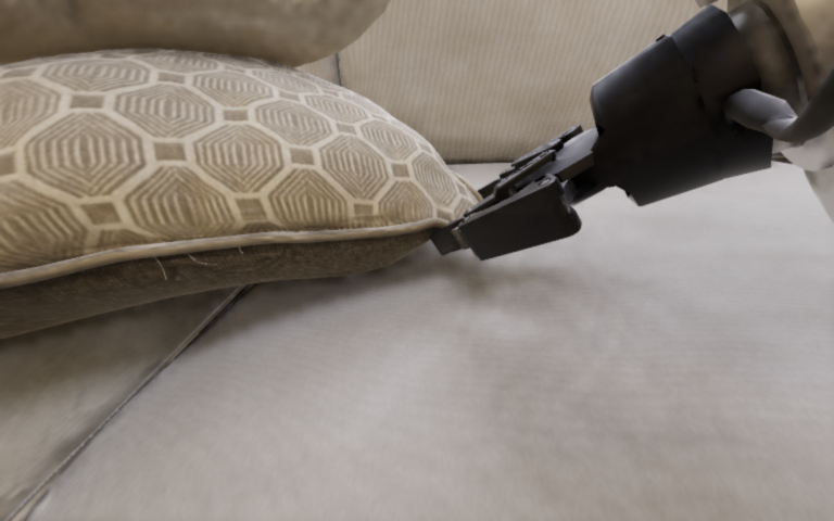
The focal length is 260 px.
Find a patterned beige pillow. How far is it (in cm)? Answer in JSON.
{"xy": [156, 186], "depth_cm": 13.4}
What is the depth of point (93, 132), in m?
0.128
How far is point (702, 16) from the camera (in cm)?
10.6
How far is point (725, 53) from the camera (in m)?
0.095
